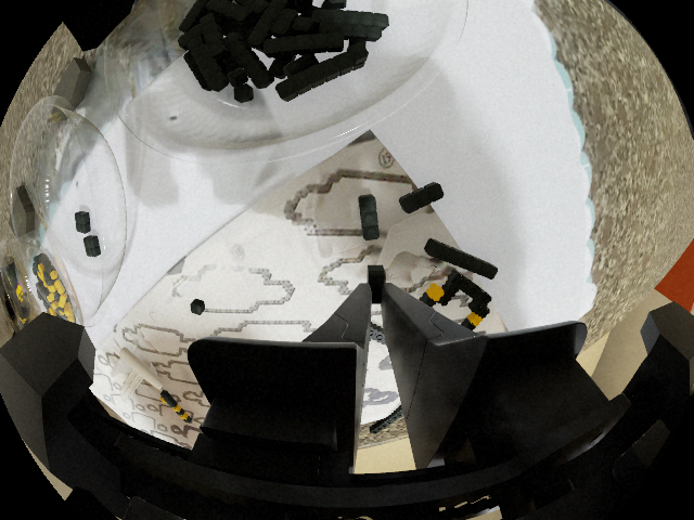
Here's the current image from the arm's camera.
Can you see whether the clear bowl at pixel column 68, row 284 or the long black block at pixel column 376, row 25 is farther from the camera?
The clear bowl.
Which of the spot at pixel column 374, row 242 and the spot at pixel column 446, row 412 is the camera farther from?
The spot at pixel column 374, row 242.
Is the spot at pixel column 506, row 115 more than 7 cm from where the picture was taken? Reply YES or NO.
YES.
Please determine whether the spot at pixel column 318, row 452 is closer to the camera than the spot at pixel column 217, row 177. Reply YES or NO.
YES.
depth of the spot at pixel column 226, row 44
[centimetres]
8.5 cm.
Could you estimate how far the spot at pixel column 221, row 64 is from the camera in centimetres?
9.3 cm.
